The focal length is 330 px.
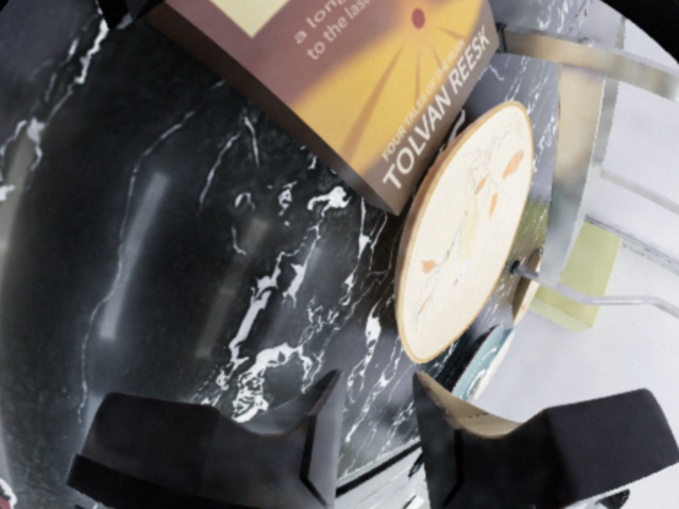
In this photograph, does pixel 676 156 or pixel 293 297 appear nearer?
pixel 293 297

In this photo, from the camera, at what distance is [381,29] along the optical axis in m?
0.093

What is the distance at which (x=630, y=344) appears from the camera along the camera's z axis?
0.672 metres

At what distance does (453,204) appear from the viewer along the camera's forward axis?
0.651ft

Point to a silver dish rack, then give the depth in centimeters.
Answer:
[584, 152], 19.1 centimeters

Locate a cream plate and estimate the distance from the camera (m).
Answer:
(482, 169), 0.211 m

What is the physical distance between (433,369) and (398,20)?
0.353 m

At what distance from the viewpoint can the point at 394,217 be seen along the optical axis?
17.6cm

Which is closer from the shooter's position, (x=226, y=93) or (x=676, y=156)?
(x=226, y=93)

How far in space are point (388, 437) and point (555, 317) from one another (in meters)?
0.690

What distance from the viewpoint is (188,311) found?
10.6 cm

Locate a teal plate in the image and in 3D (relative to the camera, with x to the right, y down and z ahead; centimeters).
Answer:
[468,376], at (22.3, 21.2, 50.6)

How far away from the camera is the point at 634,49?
0.284 meters

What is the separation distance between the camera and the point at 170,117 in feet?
0.258

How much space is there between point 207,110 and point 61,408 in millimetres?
108

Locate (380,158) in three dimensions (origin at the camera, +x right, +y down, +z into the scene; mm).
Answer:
(15, -37, 121)

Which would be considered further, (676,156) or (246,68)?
(676,156)

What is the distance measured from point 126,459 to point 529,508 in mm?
47

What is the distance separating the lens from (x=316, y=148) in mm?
111

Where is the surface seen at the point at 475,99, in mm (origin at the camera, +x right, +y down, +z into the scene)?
(87, -107, 188)
